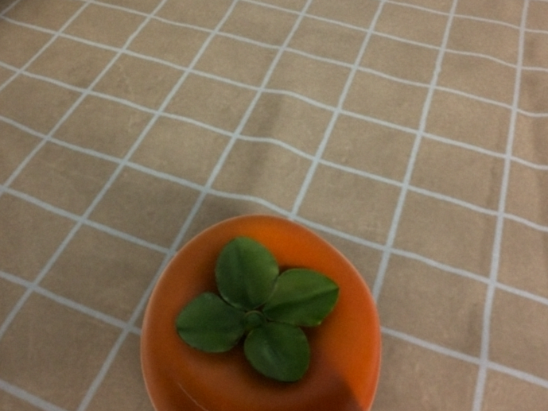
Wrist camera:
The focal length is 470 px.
The orange persimmon @ (259, 334) — depth (centimeters)?
Answer:
14.9
how much deeper in the frame is the spot at pixel (360, 143) than the spot at pixel (269, 259)
(in centimeters)
Answer:
10.4
Please determine whether the spot at pixel (61, 60) is closer to the camera than the spot at pixel (534, 399). Return a boolean.
Answer:
False
From the camera, how far is the spot at pixel (336, 53) (centimeters)?
Answer:
30.2
What's the distance from my viewpoint to the spot at pixel (300, 5) (centimeters)?
Answer:
32.9
